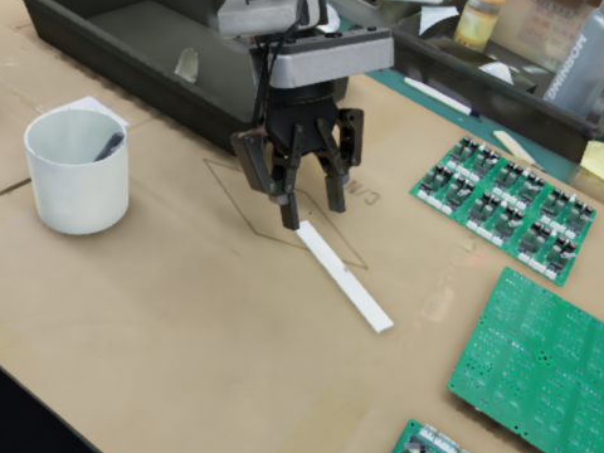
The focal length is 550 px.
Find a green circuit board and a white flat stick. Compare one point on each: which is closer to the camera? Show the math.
Green circuit board: pixel (493, 203), depth: about 68.5 cm
White flat stick: pixel (346, 276), depth: about 55.8 cm
Compare the depths: 55.8 < 68.5
Closer to the camera: white flat stick
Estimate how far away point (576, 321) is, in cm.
56.8
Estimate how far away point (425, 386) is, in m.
0.49
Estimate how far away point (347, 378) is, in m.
0.48
